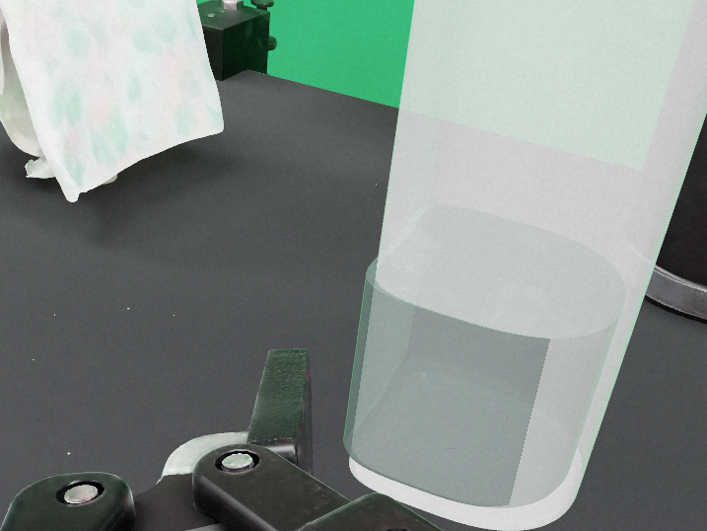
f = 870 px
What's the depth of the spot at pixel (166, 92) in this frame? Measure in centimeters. Its depth is about 42.6 centimeters.
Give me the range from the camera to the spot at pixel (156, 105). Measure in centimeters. The spot at pixel (156, 105) sits about 42.4 centimeters away.
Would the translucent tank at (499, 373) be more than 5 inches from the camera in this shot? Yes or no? Yes.
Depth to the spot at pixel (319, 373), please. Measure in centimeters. Roughly 33.6 centimeters.
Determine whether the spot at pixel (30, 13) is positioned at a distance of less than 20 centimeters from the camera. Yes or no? No.
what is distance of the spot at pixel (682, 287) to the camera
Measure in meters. Around 0.398 meters.
